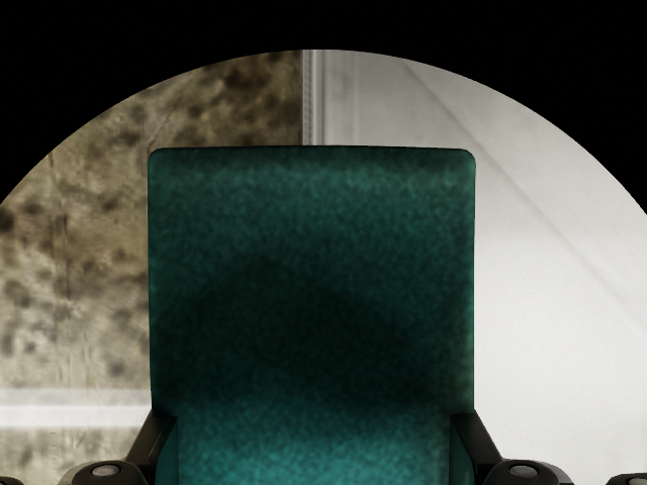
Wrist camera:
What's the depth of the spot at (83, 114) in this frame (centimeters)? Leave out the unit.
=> 1.7
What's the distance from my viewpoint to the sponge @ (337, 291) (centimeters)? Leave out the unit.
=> 17.0
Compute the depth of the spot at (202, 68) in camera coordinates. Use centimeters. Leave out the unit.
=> 23.1
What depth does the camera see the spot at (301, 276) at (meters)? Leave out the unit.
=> 0.169
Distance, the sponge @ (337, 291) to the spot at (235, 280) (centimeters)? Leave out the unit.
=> 2.2
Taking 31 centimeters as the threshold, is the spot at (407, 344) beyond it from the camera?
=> no
